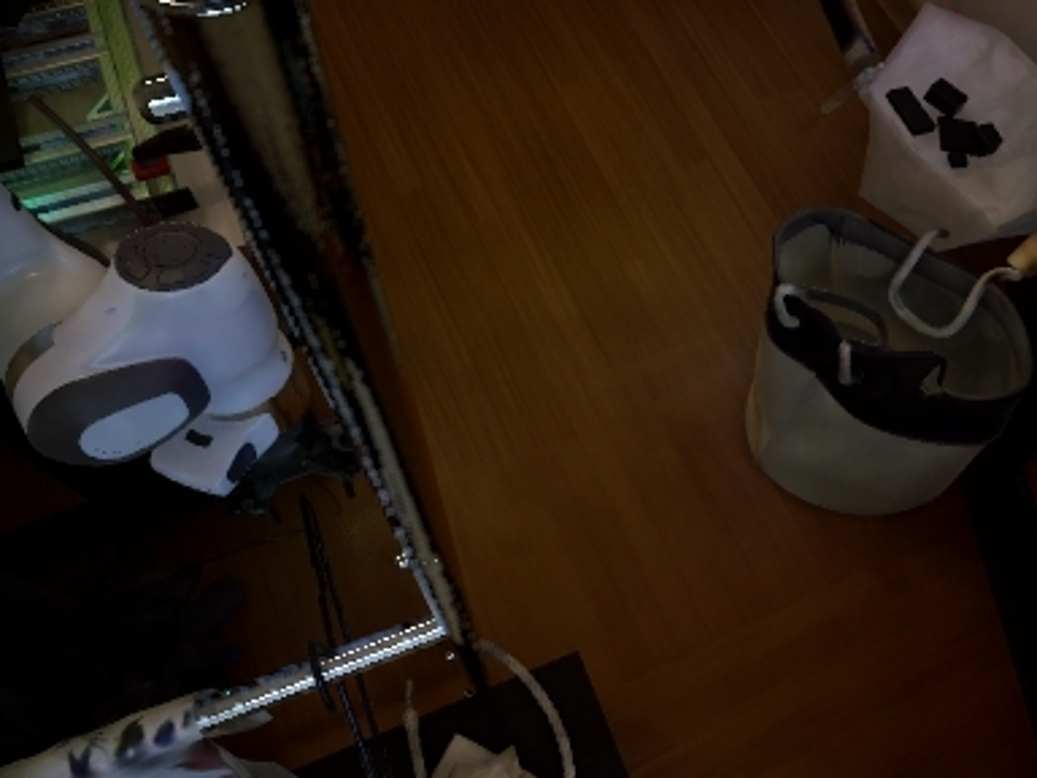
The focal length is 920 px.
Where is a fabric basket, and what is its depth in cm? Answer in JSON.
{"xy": [849, 390], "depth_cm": 134.8}
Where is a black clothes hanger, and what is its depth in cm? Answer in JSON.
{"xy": [311, 657], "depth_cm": 63.7}
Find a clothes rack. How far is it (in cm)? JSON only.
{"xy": [284, 182], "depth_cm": 16.7}
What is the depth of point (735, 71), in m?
2.023
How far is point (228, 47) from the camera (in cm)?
13.7
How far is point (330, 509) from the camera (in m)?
1.562
